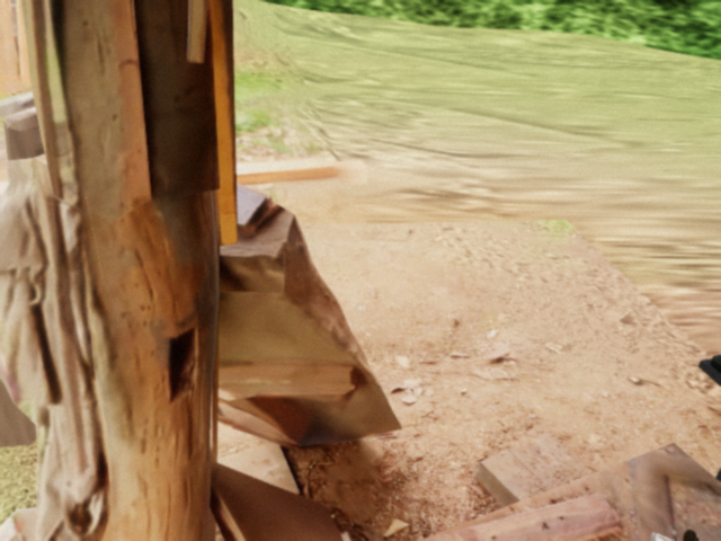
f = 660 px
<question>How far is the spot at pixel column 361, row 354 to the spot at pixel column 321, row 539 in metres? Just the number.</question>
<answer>0.44</answer>
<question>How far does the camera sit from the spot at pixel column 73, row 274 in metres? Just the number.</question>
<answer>0.79</answer>
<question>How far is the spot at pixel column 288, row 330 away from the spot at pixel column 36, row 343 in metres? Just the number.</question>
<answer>0.47</answer>
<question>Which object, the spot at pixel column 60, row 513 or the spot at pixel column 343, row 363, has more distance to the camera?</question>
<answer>spot at pixel column 343, row 363</answer>
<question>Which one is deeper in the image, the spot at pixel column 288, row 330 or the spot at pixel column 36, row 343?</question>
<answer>spot at pixel column 288, row 330</answer>
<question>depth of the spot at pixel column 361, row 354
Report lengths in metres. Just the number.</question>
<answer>1.32</answer>
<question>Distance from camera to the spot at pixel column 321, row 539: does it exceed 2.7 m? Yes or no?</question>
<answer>no</answer>
